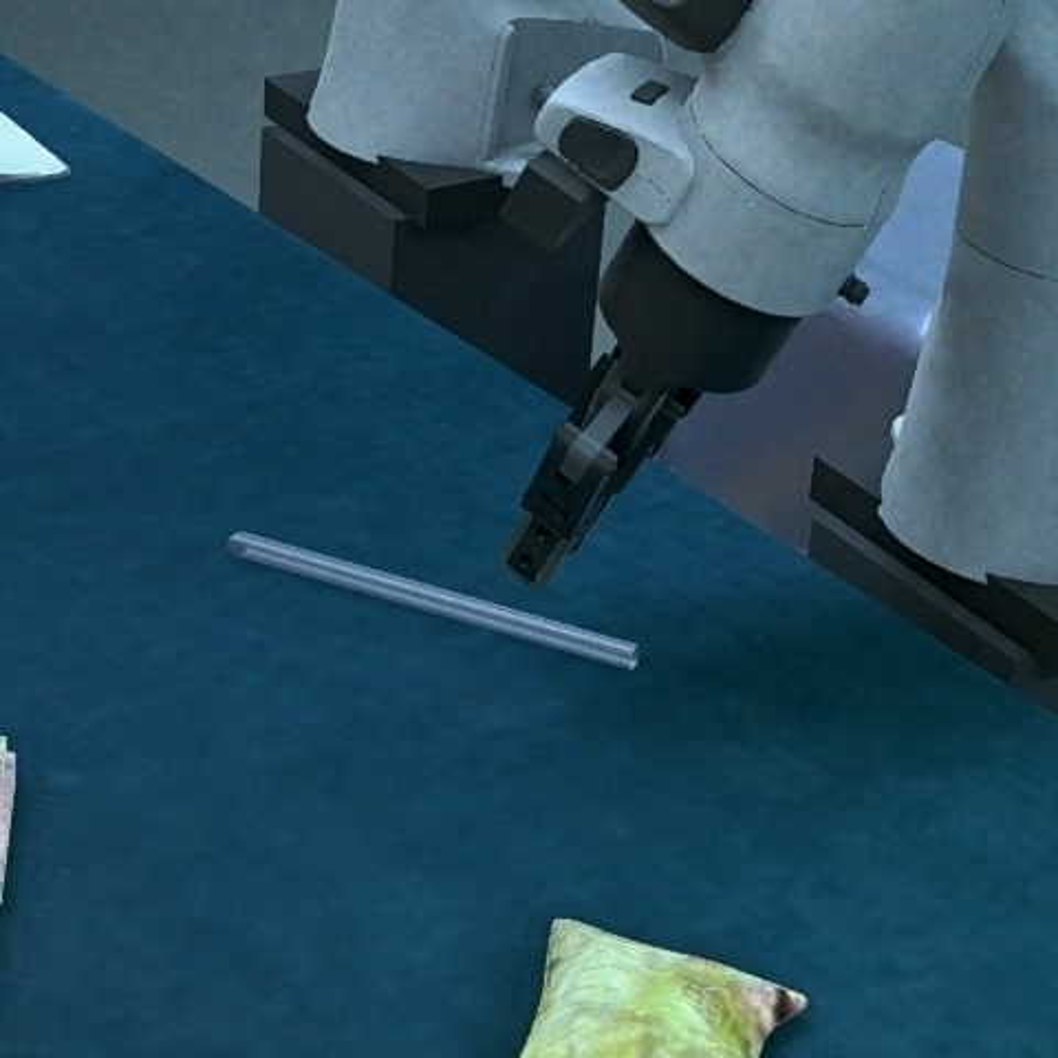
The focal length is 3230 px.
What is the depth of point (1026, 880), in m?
1.23
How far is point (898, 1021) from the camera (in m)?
1.15
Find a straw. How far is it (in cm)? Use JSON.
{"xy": [314, 569], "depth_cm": 137.0}
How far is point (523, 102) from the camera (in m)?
1.74
